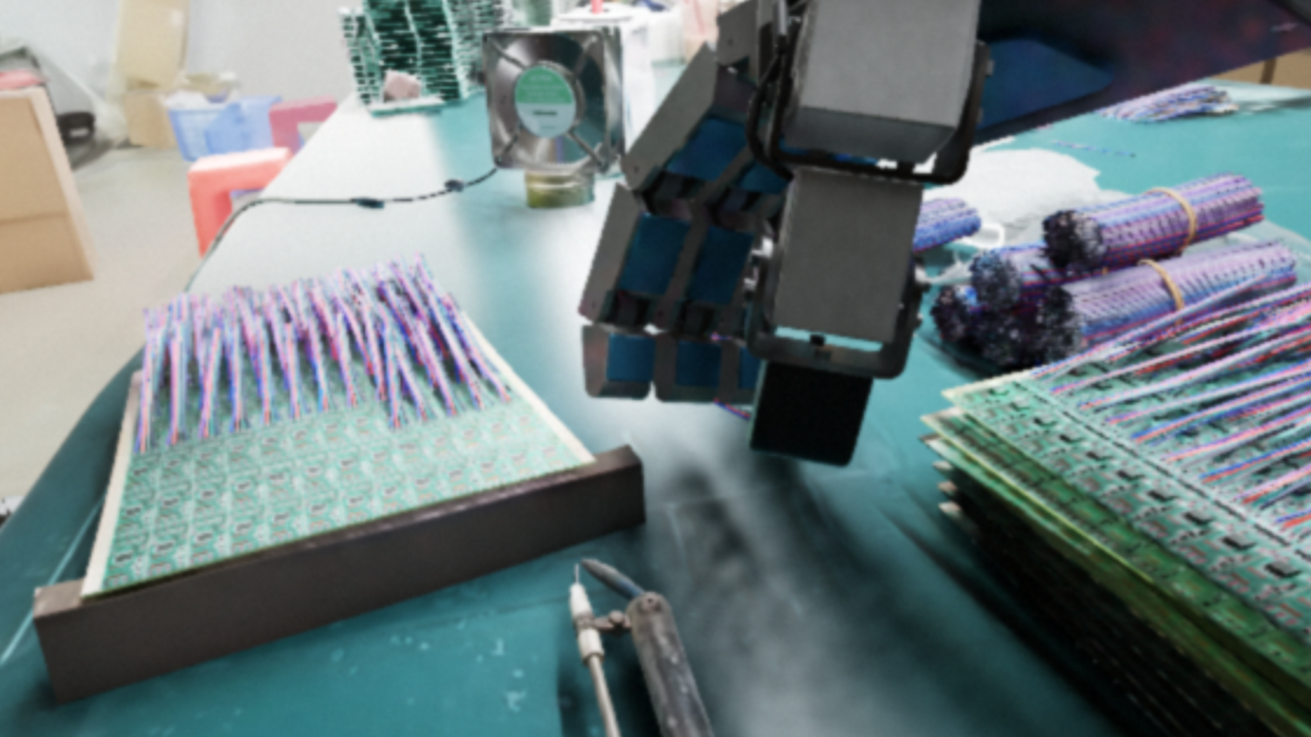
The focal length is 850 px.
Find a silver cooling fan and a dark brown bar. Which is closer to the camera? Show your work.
Silver cooling fan: pixel (539, 78), depth ~ 73.9 cm
Dark brown bar: pixel (176, 621), depth ~ 26.8 cm
Comparison: 26.8 < 73.9
Answer: dark brown bar
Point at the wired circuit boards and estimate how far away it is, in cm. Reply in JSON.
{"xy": [1237, 483], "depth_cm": 24.3}
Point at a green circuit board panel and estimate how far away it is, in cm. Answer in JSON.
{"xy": [275, 459], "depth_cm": 32.8}
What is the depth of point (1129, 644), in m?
0.233
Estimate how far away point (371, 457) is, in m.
0.324
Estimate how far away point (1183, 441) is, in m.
0.265
